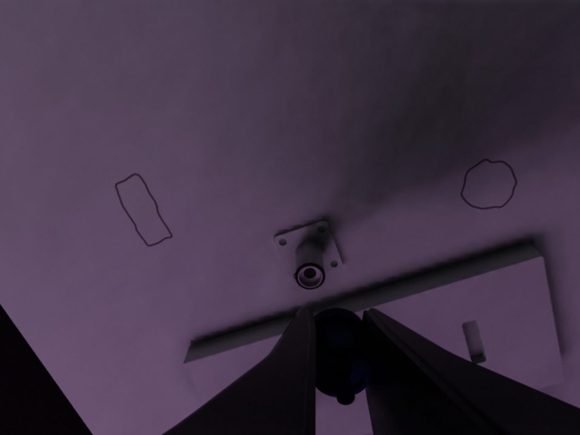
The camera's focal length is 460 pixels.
Which is the closer of the two, the point at (290, 145) or the point at (155, 311)?
(A) the point at (290, 145)
(B) the point at (155, 311)
Answer:
(A) the point at (290, 145)
Tell me which of the point at (52, 340) and the point at (248, 70) is more distant from the lens.
(A) the point at (248, 70)
(B) the point at (52, 340)
Answer:
(B) the point at (52, 340)
Could you tell me how far apart the point at (579, 281) and the point at (155, 311) really are?
(A) 0.069 m
(B) 0.137 m
(C) 0.193 m
(D) 0.098 m
Answer:
(B) 0.137 m
The point at (52, 340) to the point at (290, 145), how far?
(A) 0.030 m
(B) 0.105 m
(C) 0.069 m
(D) 0.046 m
Answer:
(B) 0.105 m
How far away from the viewer does the point at (237, 176) sit?
(A) 0.254 m
(B) 0.482 m
(C) 0.134 m
Answer:
(C) 0.134 m
